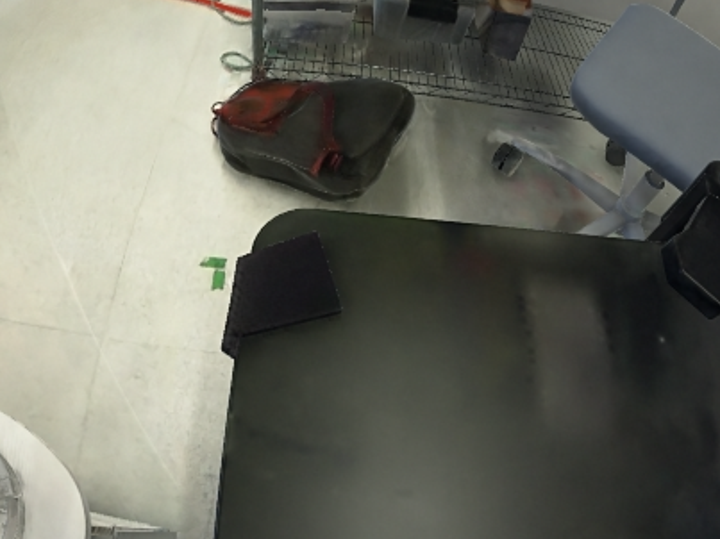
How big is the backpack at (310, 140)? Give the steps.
True size ≈ 37.3 cm
Edge pixels: (219, 142), (399, 139)
Size in pixels = √((399 − 219)² + (142 − 139)²) = 180 px
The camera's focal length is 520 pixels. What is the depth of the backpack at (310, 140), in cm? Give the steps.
Depth = focal length × true size / size in pixels = 520 × 37.3 / 180 = 107.8 cm
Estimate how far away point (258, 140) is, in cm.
98.3
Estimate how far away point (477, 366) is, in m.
0.137
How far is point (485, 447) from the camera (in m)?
0.124
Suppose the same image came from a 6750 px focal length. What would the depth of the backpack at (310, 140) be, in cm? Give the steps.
Depth = focal length × true size / size in pixels = 6750 × 37.3 / 180 = 1398.7 cm
